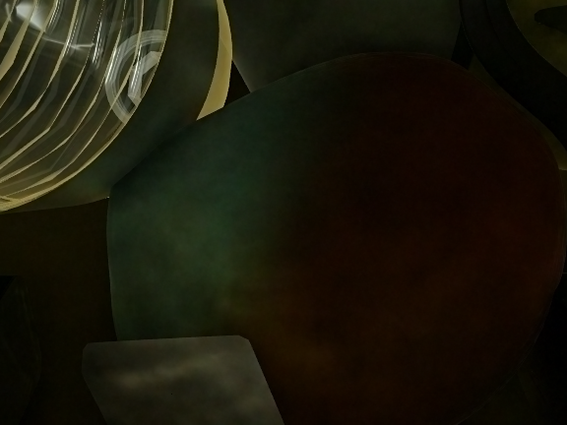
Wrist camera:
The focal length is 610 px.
<question>what's the real distance the dark strap near (x=498, y=49) to point (x=239, y=220)
In cm, please.</question>
<answer>5.1 cm</answer>
<question>I want to know how far point (x=157, y=132) is from point (x=414, y=265). In cm, please.</question>
<answer>4.4 cm</answer>
<question>what is distance between point (x=290, y=143) and point (x=241, y=114)
In cm, please.</question>
<answer>1.3 cm</answer>
<question>distance from camera to point (x=241, y=114)? In cm, please.</question>
<answer>9.7 cm</answer>
